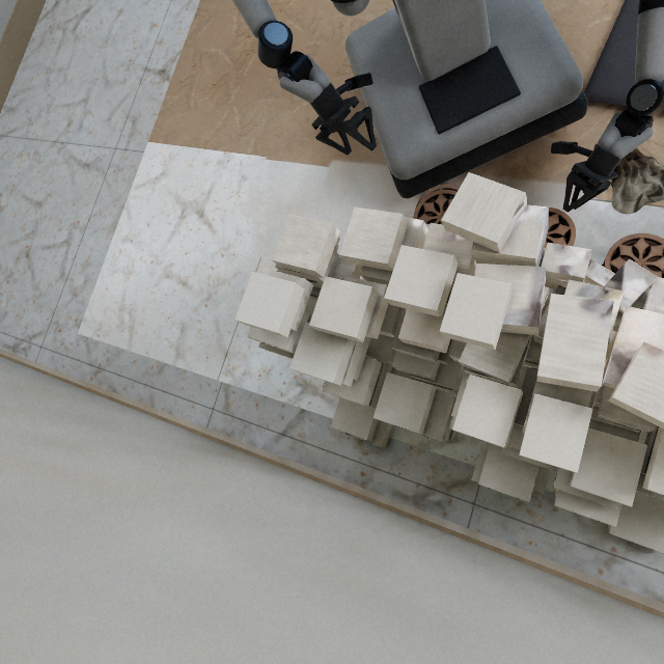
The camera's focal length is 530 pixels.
what is distance of the point at <633, 431> to the camera
Use inches. Tell me briefly.

I'd estimate 37.2 inches.

please estimate depth for the wooden block at pixel <471, 321>
Use inches. Tell me briefly.

Its depth is about 32.4 inches.

Which of these is closer to the viewer: the point at <515, 121> or the point at <589, 272>? Tell me briefly.

The point at <589, 272> is the nearer one.

How far are the wooden block at pixel <471, 321> and the point at <633, 431> from each other, in inches? Tell me briefly.

Estimated: 15.6 inches.

How far is the point at <551, 515> to the point at <380, 405>, in inches? Tell me briefly.

18.3 inches

Estimate, in the real 3D scene, the distance from the point at <589, 272> to the point at <88, 301>. Use inches. Tell me briefly.

I get 61.8 inches.

How far would I have to move to get from the point at <515, 121> to the point at <88, 139> in a straight line, in inches? Tell me briefly.

Somewhere around 62.6 inches.

